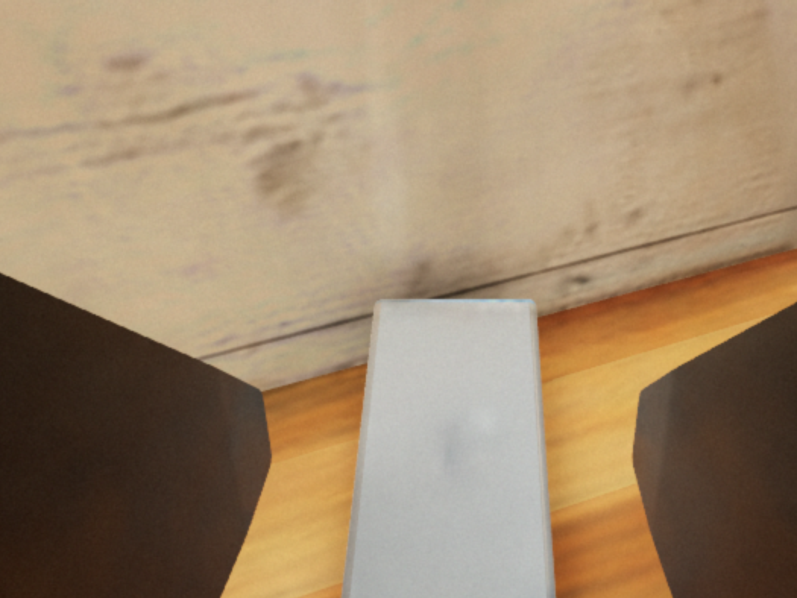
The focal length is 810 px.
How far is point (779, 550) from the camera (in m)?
0.061
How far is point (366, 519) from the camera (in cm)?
11.8
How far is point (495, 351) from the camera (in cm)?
14.0
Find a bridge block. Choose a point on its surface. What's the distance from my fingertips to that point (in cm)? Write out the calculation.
Where the fingertips would meet: at (451, 422), depth ≈ 10.7 cm
Bridge block: at (430, 428), depth ≈ 12.9 cm
Forward = object depth - fingertip depth = 12.9 - 10.7 = 2.2 cm
Right of the fingertips ≈ -0.4 cm
Down from the fingertips ≈ 0.4 cm
Straight-line distance = √(forward² + right² + down²) = √(2.2² + (-0.4)² + 0.4²) = 2.3 cm
